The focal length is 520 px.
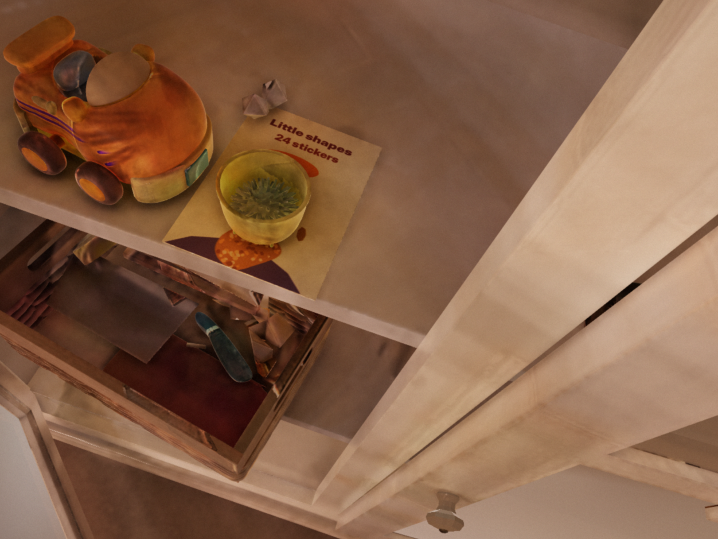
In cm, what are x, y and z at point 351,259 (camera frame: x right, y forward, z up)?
(-0.5, 35.1, 0.7)

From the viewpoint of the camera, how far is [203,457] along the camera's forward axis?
1.621ft

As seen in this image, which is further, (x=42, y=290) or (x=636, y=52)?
(x=42, y=290)

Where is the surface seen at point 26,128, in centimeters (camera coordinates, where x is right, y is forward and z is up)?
(-21.4, 33.6, 9.0)

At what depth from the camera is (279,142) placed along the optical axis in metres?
0.391

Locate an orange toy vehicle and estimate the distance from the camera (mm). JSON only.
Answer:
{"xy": [73, 100], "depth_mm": 297}

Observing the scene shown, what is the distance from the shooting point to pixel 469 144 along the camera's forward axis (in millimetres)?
429

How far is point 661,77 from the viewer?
0.131m

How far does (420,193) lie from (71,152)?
242mm

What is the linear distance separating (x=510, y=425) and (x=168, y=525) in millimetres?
769

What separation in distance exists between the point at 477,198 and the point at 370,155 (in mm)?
89

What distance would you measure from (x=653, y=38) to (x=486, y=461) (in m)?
0.272

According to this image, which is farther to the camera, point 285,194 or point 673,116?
point 285,194

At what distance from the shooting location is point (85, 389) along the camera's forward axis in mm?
528

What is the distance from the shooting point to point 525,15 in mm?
545

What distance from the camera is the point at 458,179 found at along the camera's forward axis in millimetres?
406

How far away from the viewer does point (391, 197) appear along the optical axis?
38.5 cm

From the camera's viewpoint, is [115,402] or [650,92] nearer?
[650,92]
